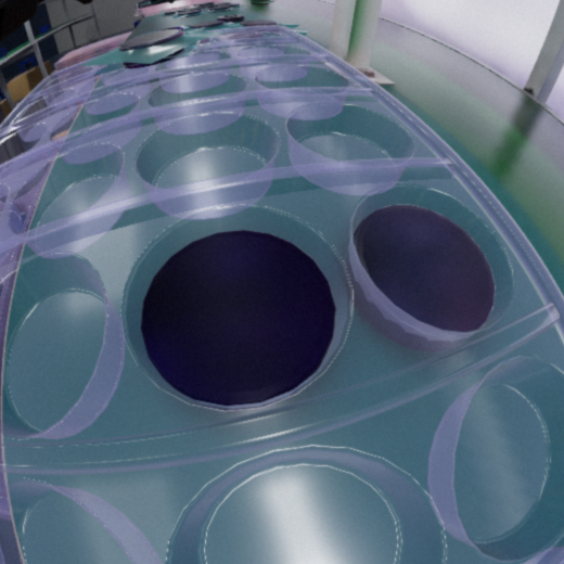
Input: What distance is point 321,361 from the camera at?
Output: Its depth is about 8.5 cm.
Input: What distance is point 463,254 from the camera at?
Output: Its depth is about 10.7 cm.
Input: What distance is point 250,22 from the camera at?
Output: Its depth is about 38.0 cm.
